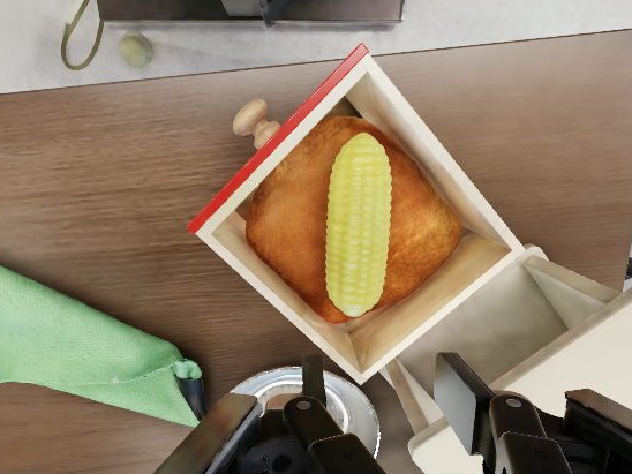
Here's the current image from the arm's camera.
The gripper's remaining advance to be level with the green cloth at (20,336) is 12.9 cm.
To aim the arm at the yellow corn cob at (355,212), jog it 0.5 cm left and 6.1 cm up.
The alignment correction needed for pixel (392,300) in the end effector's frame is 2.6 cm right and 0.4 cm up.
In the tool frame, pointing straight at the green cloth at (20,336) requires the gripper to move down.
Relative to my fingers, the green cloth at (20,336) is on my left.
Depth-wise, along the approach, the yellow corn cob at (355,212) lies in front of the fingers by 4.5 cm.
